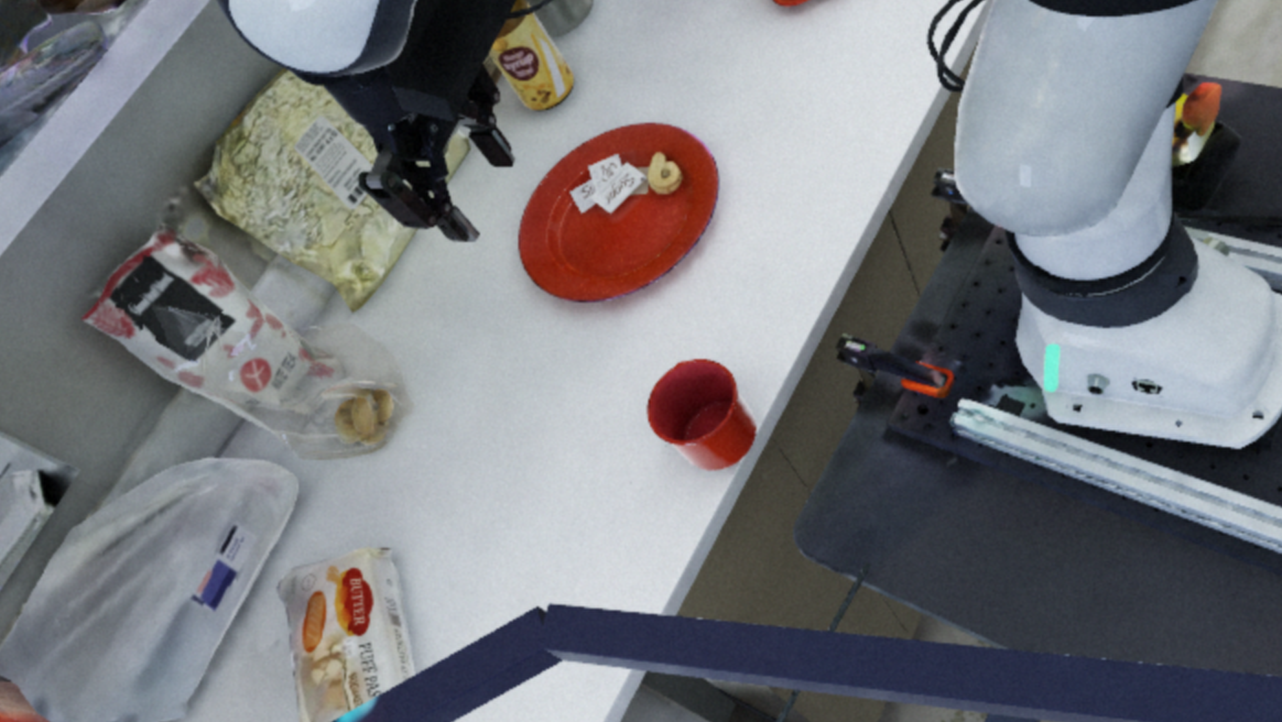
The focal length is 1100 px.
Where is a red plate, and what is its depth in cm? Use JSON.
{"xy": [636, 255], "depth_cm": 127.2}
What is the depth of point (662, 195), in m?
1.304
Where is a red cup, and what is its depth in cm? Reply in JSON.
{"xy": [727, 429], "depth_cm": 103.8}
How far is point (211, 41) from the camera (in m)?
1.225
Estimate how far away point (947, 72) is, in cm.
76.2
